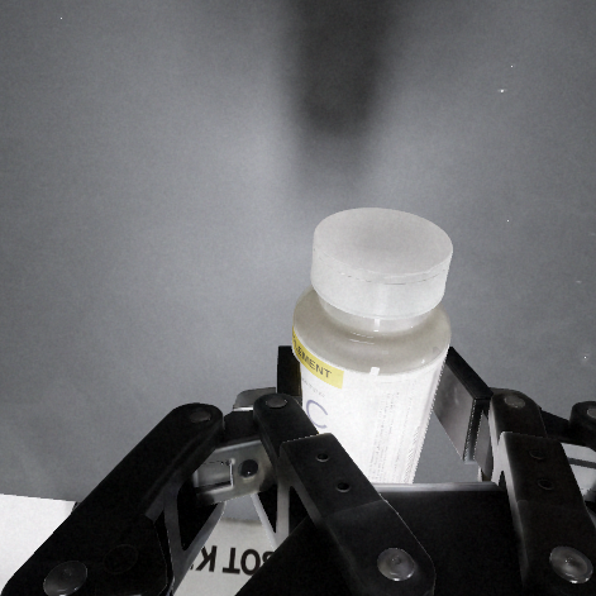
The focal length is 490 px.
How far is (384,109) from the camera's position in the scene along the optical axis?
0.899ft

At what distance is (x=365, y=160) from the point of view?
292 millimetres

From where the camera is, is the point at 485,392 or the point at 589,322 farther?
the point at 589,322

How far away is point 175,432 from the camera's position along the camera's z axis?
109 millimetres

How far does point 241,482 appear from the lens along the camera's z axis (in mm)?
118

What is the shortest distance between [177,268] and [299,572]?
0.282 m

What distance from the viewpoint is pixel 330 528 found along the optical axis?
7.7 centimetres

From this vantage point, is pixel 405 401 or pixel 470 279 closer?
pixel 405 401

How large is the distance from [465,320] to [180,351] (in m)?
0.222

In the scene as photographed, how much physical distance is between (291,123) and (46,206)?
0.540ft

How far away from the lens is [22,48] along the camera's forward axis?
25.4 centimetres

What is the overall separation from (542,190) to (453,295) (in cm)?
9.2

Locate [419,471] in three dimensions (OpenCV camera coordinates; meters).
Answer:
(0.121, 0.172, 0.485)

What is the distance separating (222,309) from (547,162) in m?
0.237

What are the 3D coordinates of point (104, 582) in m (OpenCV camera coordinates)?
(-0.028, 0.041, 0.072)

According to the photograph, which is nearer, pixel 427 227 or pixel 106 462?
pixel 427 227

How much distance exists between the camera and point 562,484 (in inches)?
3.44

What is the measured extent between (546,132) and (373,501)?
275 millimetres

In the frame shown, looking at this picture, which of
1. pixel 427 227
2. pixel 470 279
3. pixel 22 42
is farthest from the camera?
pixel 470 279

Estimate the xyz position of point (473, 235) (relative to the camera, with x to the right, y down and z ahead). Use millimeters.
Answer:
(118, -42, 324)

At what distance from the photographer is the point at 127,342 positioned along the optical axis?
37.8cm

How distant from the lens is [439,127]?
0.920 feet

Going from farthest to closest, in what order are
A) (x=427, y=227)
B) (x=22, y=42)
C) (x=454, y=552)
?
(x=22, y=42) > (x=427, y=227) > (x=454, y=552)
